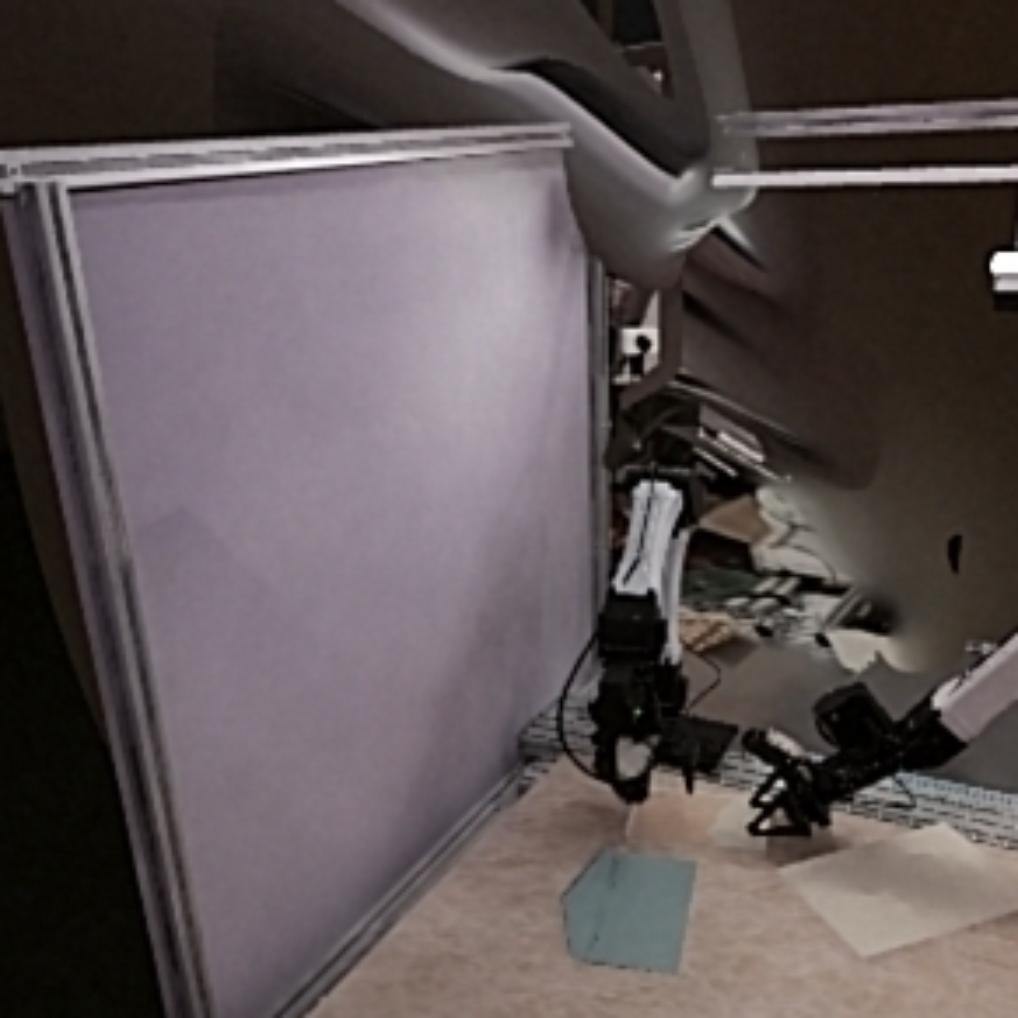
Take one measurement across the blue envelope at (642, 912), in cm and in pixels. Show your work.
Real span: about 15.1 cm
Edges: (563, 902), (688, 918)
Span in the image = sqrt((688 - 563)^2 + (918 - 902)^2) = 126 px
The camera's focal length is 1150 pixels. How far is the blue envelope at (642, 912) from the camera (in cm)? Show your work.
Depth = focal length * real span / span in the image = 1150 * 15.1 / 126 = 137.8 cm
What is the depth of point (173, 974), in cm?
116.5
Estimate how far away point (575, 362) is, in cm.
179.6
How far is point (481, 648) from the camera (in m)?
1.670
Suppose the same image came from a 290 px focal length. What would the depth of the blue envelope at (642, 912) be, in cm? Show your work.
Depth = focal length * real span / span in the image = 290 * 15.1 / 126 = 34.8 cm
